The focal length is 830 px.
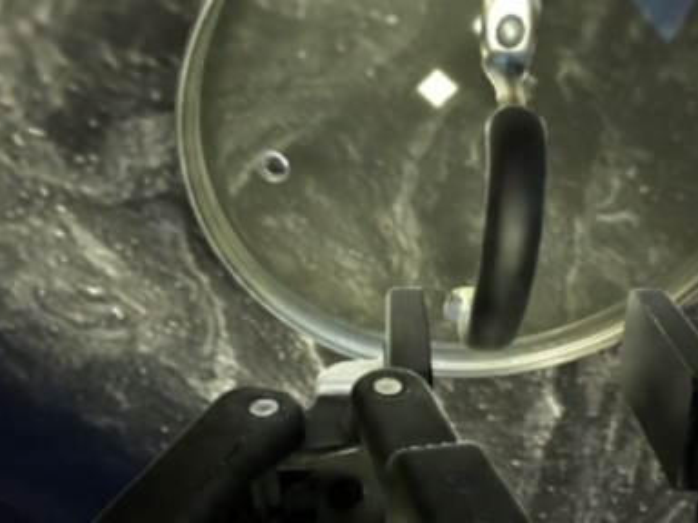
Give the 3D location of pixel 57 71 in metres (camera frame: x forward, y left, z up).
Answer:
(0.231, 0.082, 0.053)

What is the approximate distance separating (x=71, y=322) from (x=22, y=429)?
63 millimetres

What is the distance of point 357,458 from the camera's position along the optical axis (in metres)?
0.119

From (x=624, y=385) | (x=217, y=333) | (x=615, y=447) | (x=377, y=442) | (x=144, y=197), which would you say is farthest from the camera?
(x=615, y=447)

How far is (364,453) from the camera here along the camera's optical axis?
0.119 metres

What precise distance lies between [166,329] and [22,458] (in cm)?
9.7

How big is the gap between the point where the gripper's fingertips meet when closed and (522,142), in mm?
38

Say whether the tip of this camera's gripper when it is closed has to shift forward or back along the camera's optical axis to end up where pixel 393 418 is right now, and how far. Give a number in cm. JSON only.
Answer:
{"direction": "back", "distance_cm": 5.5}

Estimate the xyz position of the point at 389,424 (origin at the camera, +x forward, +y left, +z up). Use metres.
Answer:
(0.114, -0.006, -0.022)

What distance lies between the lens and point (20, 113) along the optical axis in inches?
9.43

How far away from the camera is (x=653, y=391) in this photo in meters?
0.149

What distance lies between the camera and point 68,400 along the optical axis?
309 millimetres

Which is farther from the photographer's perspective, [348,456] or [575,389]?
[575,389]

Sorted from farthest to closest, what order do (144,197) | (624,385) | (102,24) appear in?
(144,197), (102,24), (624,385)

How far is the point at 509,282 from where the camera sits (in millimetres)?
180

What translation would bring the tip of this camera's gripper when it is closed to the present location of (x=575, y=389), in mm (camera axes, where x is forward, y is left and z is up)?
(127, -46, -32)

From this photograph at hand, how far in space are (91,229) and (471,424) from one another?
6.01 inches

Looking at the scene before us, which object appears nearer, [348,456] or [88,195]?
[348,456]

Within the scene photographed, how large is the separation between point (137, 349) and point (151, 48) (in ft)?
0.372

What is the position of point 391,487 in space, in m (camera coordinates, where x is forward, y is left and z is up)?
(0.102, -0.005, -0.028)

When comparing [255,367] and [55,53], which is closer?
[55,53]

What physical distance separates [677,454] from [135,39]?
0.169 meters

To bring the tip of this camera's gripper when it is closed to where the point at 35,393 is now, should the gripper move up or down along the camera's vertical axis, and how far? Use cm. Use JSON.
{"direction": "down", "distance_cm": 3.5}

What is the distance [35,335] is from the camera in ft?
0.953

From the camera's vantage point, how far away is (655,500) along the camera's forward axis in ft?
1.089

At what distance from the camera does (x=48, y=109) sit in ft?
0.782

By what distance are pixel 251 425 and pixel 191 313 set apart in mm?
173
